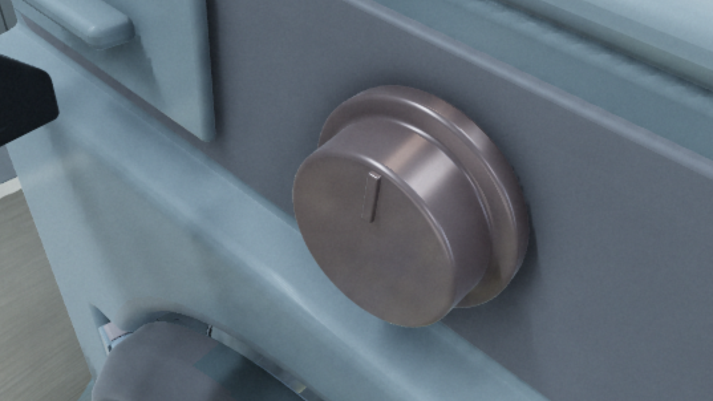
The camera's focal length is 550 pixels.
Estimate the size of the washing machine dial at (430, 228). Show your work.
Physical span ≈ 4.8 cm
Opposite edges: (325, 123), (497, 295)
Span in pixels = sqrt((497 - 325)^2 + (295 - 123)^2) = 243 px
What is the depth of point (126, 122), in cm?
17.9
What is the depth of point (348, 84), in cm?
11.3
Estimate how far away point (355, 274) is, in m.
0.108
